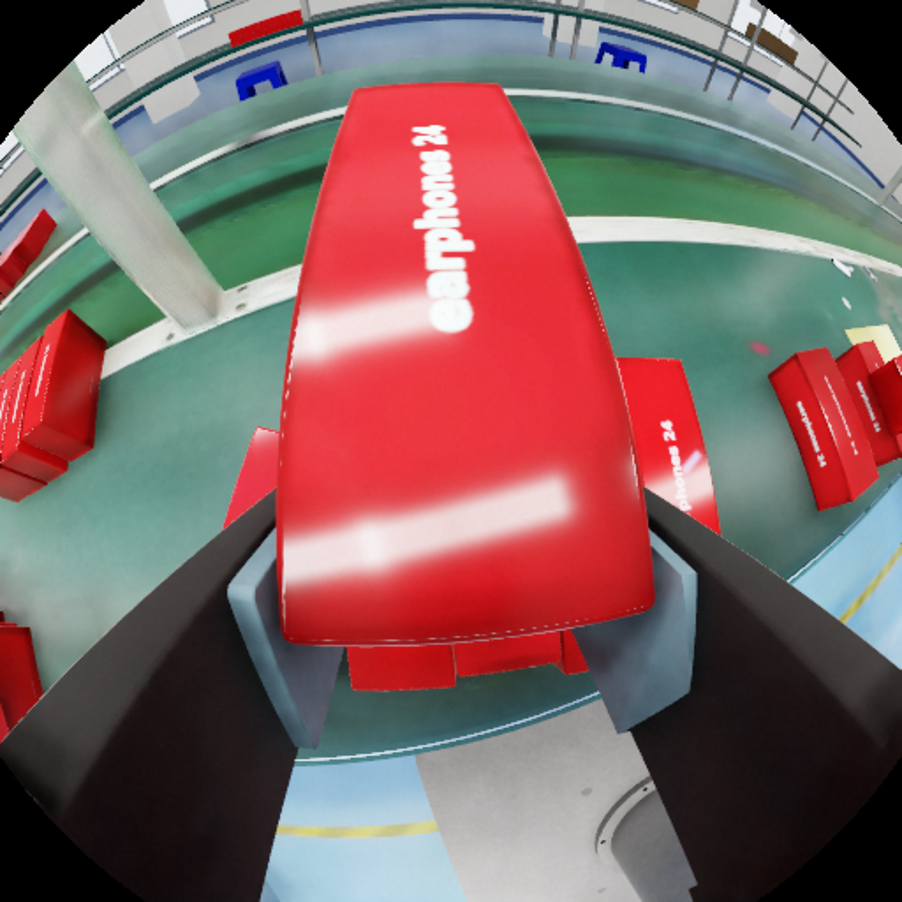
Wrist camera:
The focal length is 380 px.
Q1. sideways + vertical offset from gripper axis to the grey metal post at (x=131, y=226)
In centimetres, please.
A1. Relative to where the gripper currently aims, the grey metal post at (x=131, y=226) lies 19.3 cm left and 13.1 cm up.

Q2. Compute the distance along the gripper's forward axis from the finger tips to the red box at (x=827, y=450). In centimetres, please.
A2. Only counting the approach direction, the red box at (x=827, y=450) is forward of the fingertip plane by 10.0 cm.

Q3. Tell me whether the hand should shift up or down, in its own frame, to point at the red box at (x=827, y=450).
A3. For pointing at the red box at (x=827, y=450), the required vertical shift in the tool frame is down.

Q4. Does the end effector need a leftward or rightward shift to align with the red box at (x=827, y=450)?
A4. The lateral correction needed for the red box at (x=827, y=450) is to the right.

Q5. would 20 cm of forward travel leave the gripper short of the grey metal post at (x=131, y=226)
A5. No.

